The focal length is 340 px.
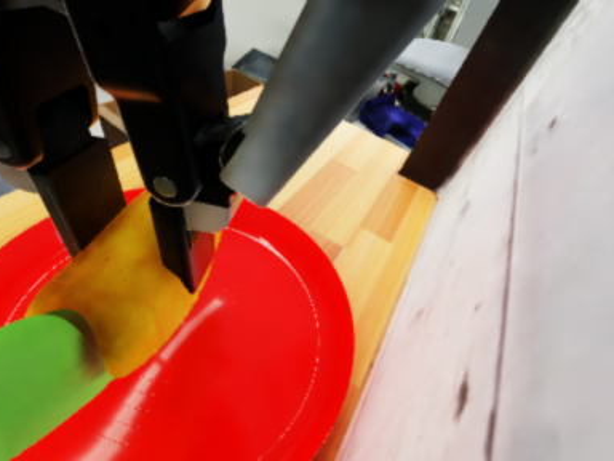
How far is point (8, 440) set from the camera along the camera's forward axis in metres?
0.062

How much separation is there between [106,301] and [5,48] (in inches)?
2.18

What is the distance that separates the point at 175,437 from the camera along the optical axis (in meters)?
0.146

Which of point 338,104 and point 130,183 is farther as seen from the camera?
point 130,183

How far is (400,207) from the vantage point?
1.017ft

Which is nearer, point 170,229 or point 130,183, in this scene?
point 170,229

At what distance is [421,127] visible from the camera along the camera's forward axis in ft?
5.628

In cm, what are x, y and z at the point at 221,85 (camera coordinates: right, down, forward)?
(-2.0, -3.4, 8.0)

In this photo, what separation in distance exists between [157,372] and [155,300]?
8.9 cm

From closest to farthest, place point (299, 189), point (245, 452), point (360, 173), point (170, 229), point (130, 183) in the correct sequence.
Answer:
point (170, 229) → point (245, 452) → point (130, 183) → point (299, 189) → point (360, 173)

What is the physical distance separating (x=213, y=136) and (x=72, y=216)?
0.049 metres

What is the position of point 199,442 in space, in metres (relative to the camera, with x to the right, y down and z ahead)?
(-0.046, 0.091, 0.146)

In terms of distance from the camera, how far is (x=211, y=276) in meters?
0.203

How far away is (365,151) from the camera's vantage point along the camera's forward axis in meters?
0.367

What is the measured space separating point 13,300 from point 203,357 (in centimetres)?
9.7

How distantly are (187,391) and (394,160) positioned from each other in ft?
0.979

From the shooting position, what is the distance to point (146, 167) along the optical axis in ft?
0.230

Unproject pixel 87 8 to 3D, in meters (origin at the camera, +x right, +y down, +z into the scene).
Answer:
(-0.032, -0.032, 0.049)

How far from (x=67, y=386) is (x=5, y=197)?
0.696 ft

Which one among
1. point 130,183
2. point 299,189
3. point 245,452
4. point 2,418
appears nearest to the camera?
point 2,418

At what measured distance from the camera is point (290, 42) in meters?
0.053

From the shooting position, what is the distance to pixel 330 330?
19.5cm

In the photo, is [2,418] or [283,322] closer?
[2,418]
